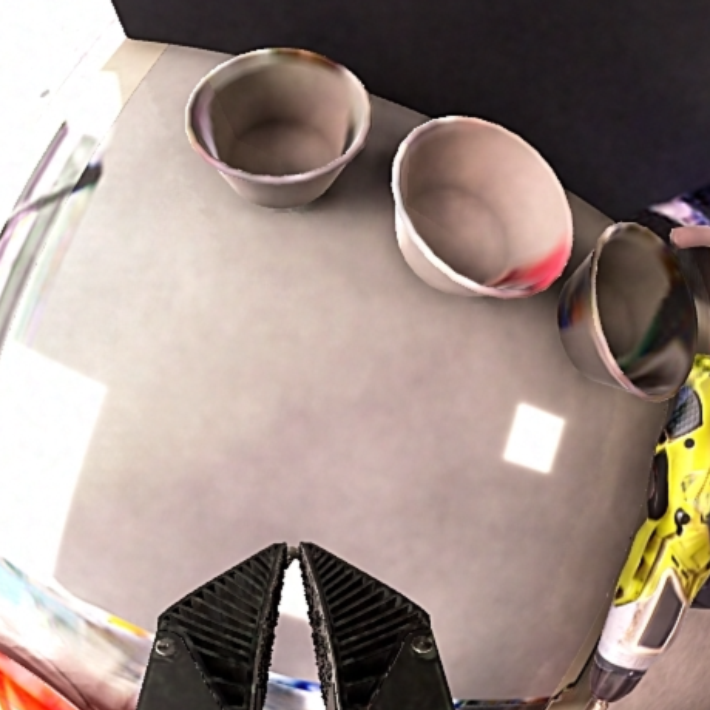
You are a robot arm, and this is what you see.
In camera coordinates, the yellow power drill at (681, 564) has a depth of sixteen centimetres.
The Euclidean distance from the yellow power drill at (681, 564) to the small round tub at (608, 329) measures fourteen centimetres.
Measured from the camera, the farther of the small round tub at (608, 329) and the curved cable at (698, 233) is the small round tub.
The depth gap between the surface at (619, 37) and the farther surface at (632, 639) is four centimetres.
The distance of the surface at (682, 335) from the curved cable at (698, 233) is about six centimetres.
The surface at (553, 19) is at a depth of twelve centimetres.
Looking through the camera, the surface at (682, 335) is about eighteen centimetres away.
